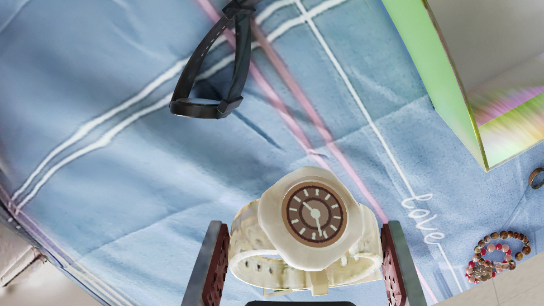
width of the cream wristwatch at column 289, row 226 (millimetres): 62
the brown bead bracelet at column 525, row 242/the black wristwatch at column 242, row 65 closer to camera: black wristwatch
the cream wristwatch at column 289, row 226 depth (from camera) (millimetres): 116
